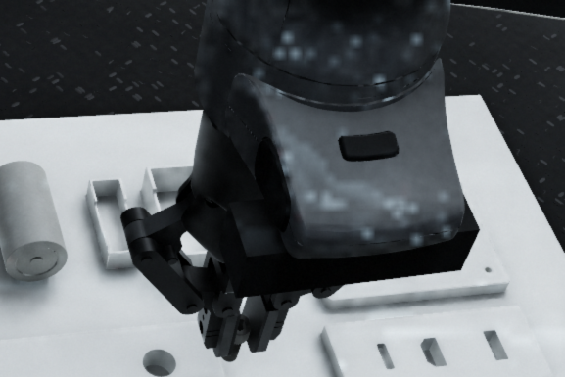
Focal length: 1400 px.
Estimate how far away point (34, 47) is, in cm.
87.4
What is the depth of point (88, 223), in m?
0.776
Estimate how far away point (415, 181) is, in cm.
49.0
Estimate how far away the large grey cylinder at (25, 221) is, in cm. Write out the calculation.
Real span: about 6.6 cm
Opposite edges: (10, 162), (41, 280)
Span in pixels = sqrt((41 - 10)^2 + (280 - 162)^2) = 122 px
Distance = focal length * real span / span in pixels = 1400 * 6.6 / 122 = 75.7 cm
